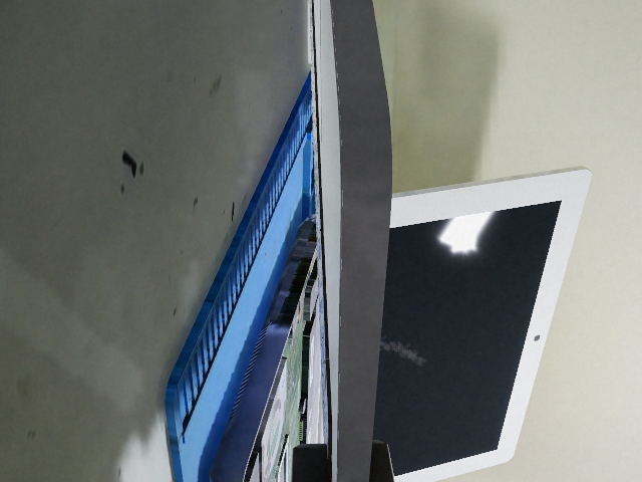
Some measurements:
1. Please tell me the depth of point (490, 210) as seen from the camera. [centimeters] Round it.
49 cm.
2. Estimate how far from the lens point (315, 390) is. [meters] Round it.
0.51 m, roughly.
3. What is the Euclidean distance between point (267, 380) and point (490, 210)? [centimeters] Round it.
Approximately 23 cm.
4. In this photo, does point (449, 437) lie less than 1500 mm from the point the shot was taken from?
yes
